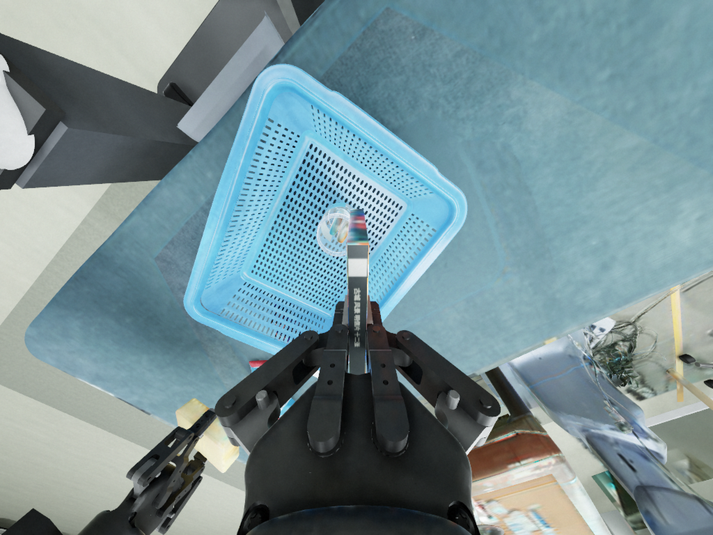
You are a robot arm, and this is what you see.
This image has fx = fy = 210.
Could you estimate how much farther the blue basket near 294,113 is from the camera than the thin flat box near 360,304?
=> about 0.12 m
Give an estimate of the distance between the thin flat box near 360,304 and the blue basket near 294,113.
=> about 0.25 m
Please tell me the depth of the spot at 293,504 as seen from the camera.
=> about 0.07 m
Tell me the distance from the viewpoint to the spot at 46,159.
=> about 0.31 m
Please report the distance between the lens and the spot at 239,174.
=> about 0.23 m
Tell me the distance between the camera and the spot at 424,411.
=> about 0.09 m
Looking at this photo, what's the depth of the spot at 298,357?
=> about 0.12 m
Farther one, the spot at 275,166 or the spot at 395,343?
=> the spot at 275,166
